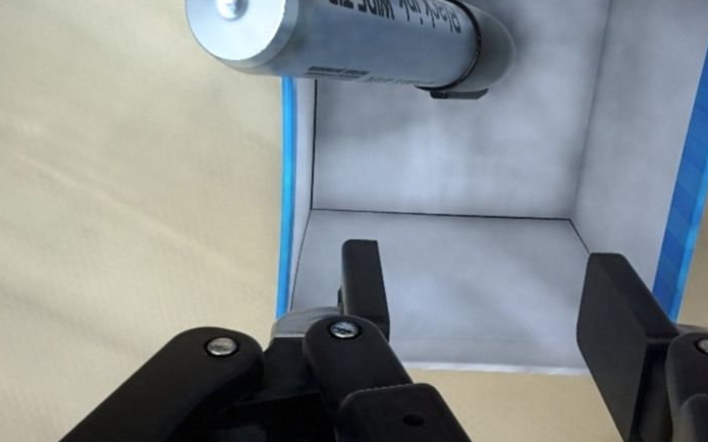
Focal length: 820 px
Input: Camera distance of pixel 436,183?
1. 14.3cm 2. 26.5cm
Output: 2. 26.5cm
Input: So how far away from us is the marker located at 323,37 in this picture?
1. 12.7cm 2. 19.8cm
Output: 1. 12.7cm
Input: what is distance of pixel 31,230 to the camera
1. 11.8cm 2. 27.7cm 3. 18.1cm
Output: 2. 27.7cm
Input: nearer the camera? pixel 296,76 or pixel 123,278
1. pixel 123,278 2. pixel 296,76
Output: 2. pixel 296,76
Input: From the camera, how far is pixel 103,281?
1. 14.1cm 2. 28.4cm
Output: 2. 28.4cm
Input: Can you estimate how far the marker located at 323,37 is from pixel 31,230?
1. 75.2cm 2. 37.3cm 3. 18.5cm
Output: 3. 18.5cm
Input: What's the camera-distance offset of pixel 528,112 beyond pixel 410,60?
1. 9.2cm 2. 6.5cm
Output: 1. 9.2cm
